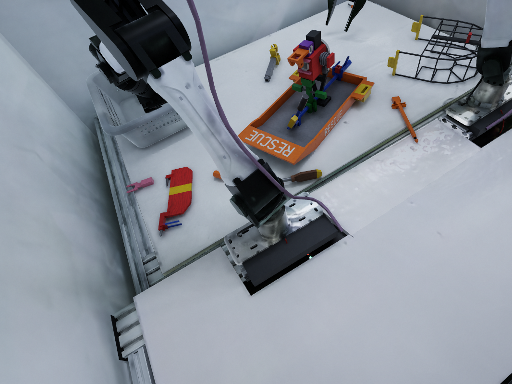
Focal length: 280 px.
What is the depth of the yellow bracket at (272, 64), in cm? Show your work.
True span ~ 11.7 cm
Endpoints: (270, 79), (277, 45)
Span in the image = sqrt((277 - 270)**2 + (79 - 45)**2) = 35 px
Depth = focal length * true span / span in the image = 280 * 11.7 / 35 = 93.6 cm
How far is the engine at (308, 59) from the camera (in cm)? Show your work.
True span ~ 9.8 cm
Endpoints: (297, 71), (327, 43)
Span in the image = sqrt((327 - 297)**2 + (71 - 43)**2) = 41 px
Depth = focal length * true span / span in the image = 280 * 9.8 / 41 = 66.9 cm
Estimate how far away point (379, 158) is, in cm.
68.7
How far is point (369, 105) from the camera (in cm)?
80.9
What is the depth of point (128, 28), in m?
0.366
